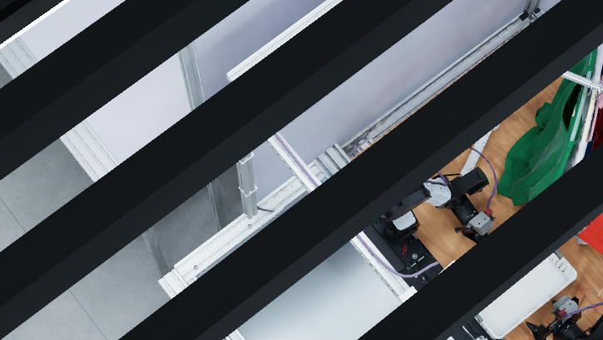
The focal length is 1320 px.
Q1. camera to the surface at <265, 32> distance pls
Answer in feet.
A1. 10.4 ft

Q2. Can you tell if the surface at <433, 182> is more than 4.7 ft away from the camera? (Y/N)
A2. Y

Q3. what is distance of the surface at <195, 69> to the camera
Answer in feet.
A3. 10.1 ft

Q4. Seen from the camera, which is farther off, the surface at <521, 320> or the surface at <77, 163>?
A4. The surface at <77, 163>

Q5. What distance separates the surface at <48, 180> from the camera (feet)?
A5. 14.9 ft

